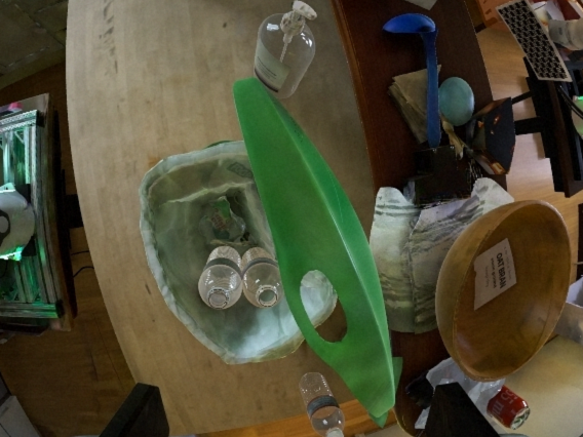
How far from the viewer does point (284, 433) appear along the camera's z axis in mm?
1614

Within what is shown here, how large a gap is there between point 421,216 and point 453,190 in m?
0.066

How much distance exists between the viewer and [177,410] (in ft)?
1.937

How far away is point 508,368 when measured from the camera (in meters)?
0.390

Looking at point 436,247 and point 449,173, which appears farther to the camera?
point 436,247

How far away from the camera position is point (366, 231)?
622 mm

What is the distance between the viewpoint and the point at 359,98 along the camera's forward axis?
44.1 cm

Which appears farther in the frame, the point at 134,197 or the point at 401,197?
the point at 134,197

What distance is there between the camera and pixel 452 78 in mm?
443

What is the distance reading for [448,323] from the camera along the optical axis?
35.4 centimetres

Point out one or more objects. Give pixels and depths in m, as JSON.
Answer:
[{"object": "wooden bowl", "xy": [504, 291], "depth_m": 0.482}, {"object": "green lid", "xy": [364, 360], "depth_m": 0.170}, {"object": "blue utensil", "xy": [433, 125], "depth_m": 0.414}, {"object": "black box", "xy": [443, 188], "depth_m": 0.421}]

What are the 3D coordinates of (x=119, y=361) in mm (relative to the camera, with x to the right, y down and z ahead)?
(-926, 762, 1412)

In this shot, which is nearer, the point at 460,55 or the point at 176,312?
the point at 176,312

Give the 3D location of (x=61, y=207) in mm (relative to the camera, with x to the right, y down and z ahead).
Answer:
(-600, -32, 677)

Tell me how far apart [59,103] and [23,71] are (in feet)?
1.030

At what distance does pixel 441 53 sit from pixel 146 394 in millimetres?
579

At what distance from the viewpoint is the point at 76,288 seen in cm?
134.4

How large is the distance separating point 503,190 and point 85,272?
1.689 m
